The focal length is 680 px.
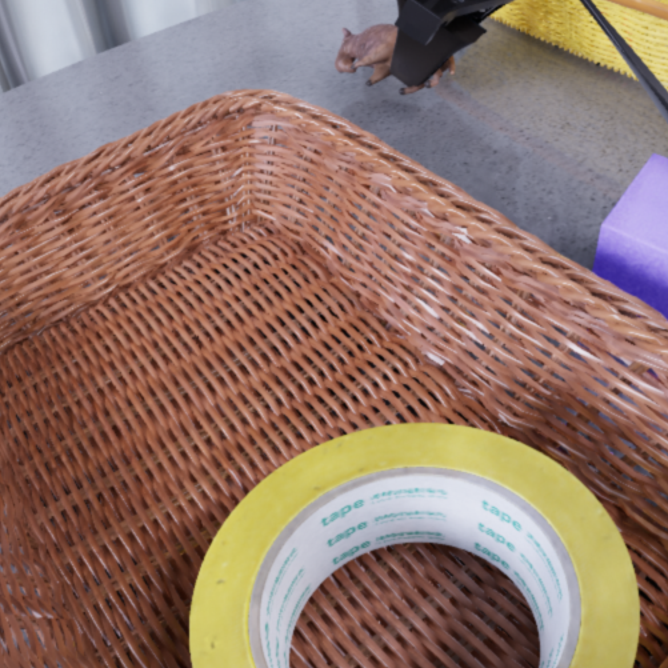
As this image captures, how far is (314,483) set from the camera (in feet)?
0.59

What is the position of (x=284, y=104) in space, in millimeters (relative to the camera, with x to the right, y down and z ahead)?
(-24, -110, 311)

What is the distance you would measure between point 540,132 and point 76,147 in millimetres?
310

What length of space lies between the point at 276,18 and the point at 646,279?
439 mm

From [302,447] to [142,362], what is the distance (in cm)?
7.9

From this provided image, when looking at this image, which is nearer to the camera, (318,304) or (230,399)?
(230,399)

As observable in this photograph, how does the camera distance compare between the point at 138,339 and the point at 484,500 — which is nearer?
the point at 484,500

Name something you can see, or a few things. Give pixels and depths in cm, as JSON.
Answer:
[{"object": "brown wicker basket", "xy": [258, 168], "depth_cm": 32.8}, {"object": "brown animal figurine", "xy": [376, 54], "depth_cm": 39.6}, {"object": "yellow tape roll", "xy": [250, 628], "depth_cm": 15.5}]

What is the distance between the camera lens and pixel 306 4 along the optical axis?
563mm

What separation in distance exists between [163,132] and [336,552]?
0.676 ft

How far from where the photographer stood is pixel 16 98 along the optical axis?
1.655ft

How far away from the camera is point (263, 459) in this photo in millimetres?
248

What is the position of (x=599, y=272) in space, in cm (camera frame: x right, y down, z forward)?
(10.5, -2.1, 25.3)

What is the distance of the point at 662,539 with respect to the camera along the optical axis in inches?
7.82

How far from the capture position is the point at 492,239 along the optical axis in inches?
9.04

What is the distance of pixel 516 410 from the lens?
0.24 m

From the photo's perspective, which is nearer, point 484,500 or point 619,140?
point 484,500

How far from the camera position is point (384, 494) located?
18.6 cm
